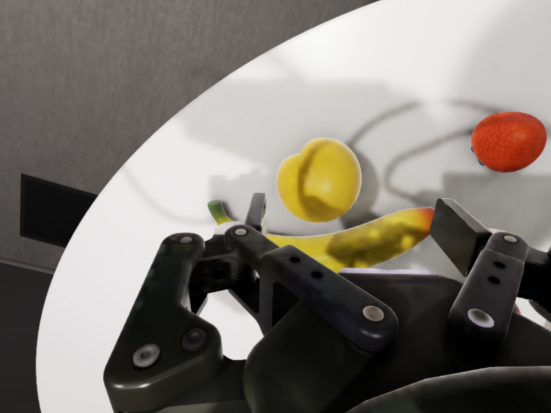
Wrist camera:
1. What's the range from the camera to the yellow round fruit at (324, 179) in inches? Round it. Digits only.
8
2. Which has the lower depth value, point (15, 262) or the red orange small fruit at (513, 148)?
red orange small fruit at (513, 148)
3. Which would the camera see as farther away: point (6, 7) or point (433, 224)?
point (6, 7)
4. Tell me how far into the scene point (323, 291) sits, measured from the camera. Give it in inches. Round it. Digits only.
3
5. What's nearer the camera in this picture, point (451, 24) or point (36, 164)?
point (451, 24)
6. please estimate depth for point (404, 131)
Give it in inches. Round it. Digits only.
9
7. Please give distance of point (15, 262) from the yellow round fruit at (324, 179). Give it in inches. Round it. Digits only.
56
